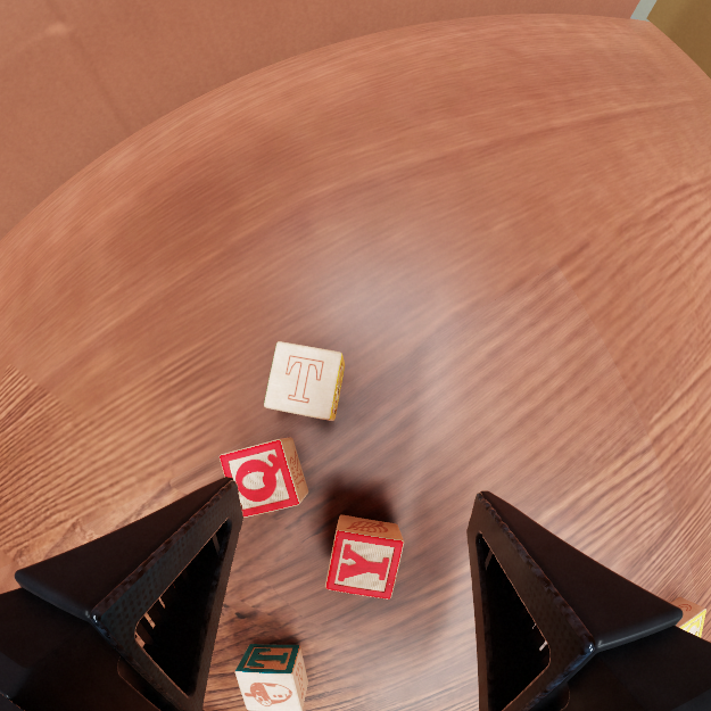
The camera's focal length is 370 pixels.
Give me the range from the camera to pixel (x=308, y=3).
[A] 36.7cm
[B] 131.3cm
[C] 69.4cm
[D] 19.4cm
D
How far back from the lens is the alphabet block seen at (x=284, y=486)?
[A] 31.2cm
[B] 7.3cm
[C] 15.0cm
C
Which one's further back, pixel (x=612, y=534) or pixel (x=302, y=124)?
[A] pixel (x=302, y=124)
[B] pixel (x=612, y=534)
A
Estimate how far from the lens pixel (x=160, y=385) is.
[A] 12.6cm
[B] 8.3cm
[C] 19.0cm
C
